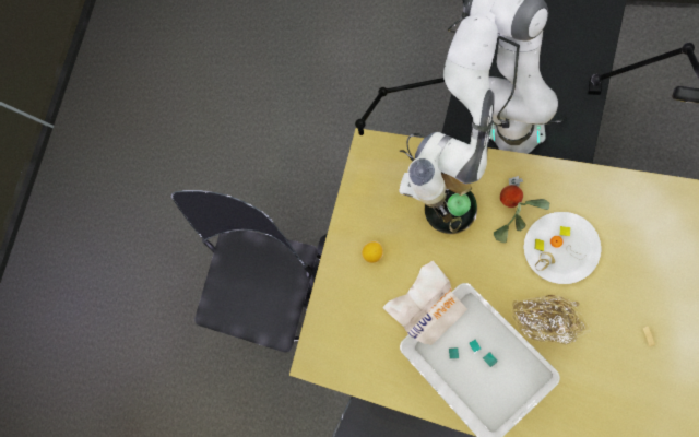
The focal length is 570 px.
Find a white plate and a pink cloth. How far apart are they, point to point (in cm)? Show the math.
White plate: pixel (572, 267), depth ≈ 177.7 cm
Pink cloth: pixel (431, 293), depth ≈ 188.5 cm
Difference across the image ≈ 43.1 cm
Depth difference = 188.5 - 177.7 = 10.8 cm
Total distance = √(difference across the image² + depth difference²) = √(43.1² + 10.8²) = 44.4 cm
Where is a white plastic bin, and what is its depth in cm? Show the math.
Pixel: (461, 385)
Edge pixels: (445, 332), (527, 413)
Apparent size = √((527 - 445)² + (413 - 332)²) = 115 px
Actual size ≈ 35.2 cm
Depth = focal length · actual size / apparent size = 570 · 35.2 / 115 = 174.5 cm
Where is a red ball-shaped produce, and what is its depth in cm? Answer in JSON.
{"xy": [510, 199], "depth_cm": 181.1}
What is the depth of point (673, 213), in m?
1.724
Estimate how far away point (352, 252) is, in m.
2.010
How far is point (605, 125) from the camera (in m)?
2.805
